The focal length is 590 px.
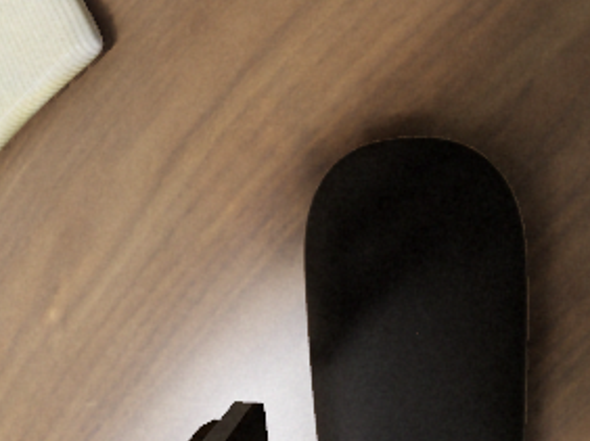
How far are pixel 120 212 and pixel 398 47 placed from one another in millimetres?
118

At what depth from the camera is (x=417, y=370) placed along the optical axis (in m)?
0.166

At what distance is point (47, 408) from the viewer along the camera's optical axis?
0.237 meters

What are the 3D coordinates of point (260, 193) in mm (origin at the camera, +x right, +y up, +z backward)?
(-12, 10, -209)

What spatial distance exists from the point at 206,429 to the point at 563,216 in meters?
0.136

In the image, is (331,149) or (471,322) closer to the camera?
(471,322)

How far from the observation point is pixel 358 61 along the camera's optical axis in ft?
0.649

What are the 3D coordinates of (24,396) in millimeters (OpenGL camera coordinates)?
(-124, -74, -240)

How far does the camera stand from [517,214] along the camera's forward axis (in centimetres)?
16.5

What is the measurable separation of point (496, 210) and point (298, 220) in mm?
71

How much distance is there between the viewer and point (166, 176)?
0.216 metres

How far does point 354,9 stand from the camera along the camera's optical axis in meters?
0.197

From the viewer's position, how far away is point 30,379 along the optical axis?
23.8 centimetres

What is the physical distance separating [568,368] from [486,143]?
0.284 ft

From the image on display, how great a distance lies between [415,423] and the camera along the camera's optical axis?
0.549 feet
